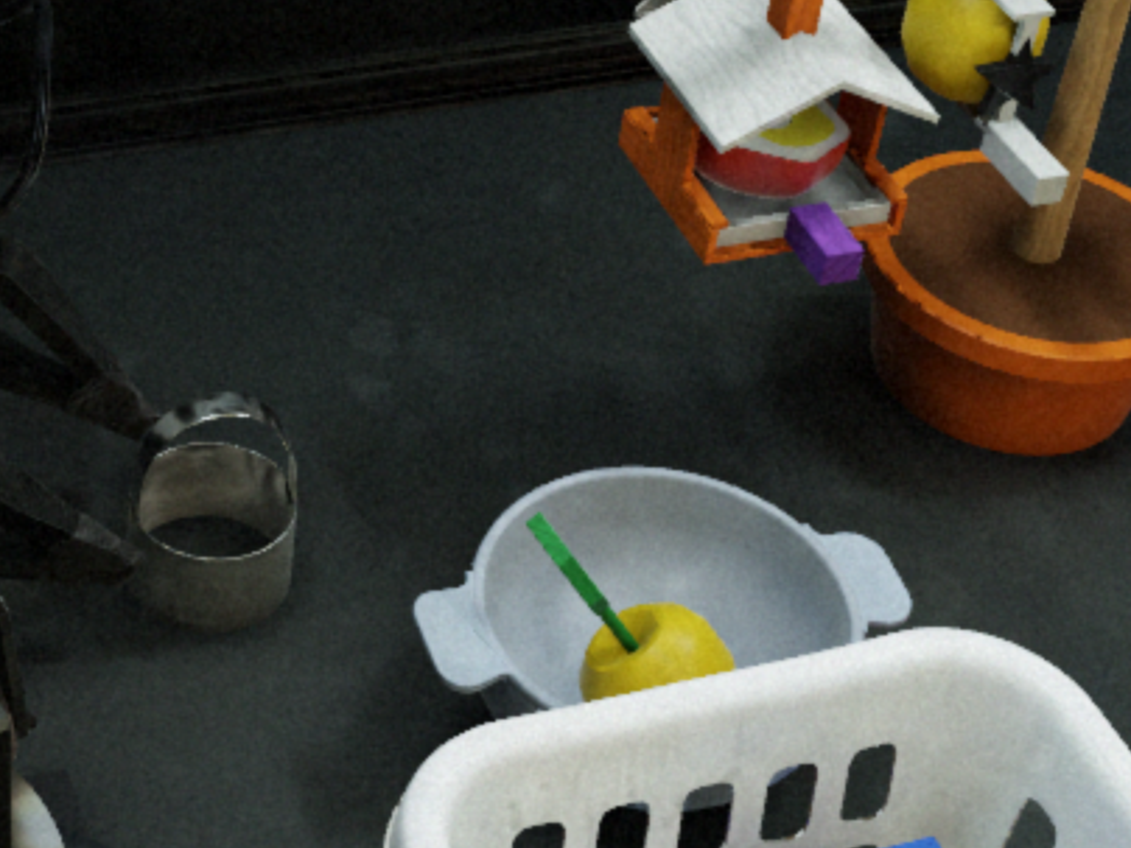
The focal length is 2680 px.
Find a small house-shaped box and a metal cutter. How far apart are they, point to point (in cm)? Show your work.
Small house-shaped box: at (718, 32), depth ≈ 88.0 cm
Metal cutter: at (186, 471), depth ≈ 90.0 cm
Difference across the image ≈ 22.9 cm
Depth difference = 90.0 − 88.0 = 2.0 cm
Distance = √(difference across the image² + depth difference²) = √(22.9² + 2.0²) = 23.0 cm
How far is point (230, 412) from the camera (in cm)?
84.5
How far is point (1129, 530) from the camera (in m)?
0.940
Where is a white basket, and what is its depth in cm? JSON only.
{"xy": [947, 787], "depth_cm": 74.5}
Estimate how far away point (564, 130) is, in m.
1.118
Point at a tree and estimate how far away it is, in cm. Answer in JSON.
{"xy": [1101, 300], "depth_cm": 95.0}
